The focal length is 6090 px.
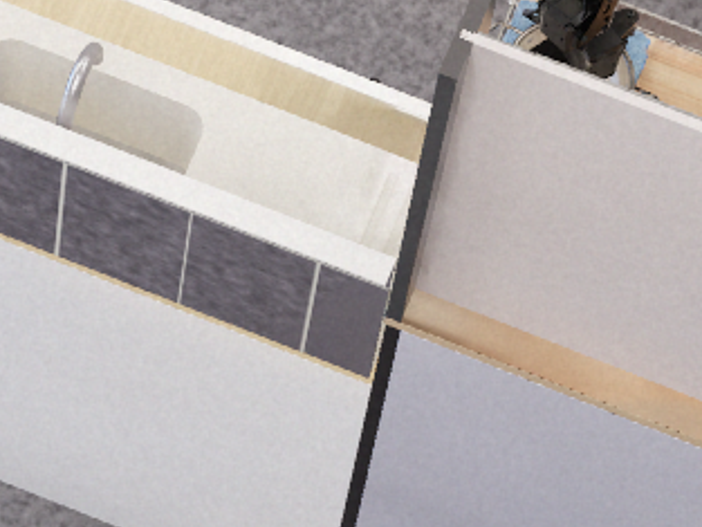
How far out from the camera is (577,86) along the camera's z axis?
13.257ft

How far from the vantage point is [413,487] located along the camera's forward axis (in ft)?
15.29

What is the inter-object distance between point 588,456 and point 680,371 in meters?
0.15

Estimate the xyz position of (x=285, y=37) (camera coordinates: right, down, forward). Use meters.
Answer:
(-0.055, -0.192, 5.158)

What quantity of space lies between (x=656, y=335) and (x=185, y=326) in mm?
409

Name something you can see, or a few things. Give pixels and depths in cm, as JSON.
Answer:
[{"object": "white cabinet", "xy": [146, 3], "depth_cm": 462.1}]

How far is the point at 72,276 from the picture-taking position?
4.55 meters

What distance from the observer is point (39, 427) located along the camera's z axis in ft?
15.88

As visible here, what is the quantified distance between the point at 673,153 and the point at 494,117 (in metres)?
0.13

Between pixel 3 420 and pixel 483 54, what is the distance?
3.028 ft

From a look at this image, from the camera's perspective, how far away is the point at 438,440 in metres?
4.57

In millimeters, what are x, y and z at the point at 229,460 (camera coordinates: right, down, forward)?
(-95, 154, 4753)

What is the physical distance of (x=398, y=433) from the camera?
4.58m

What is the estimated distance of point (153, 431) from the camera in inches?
187.40

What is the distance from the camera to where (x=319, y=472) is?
4705 millimetres
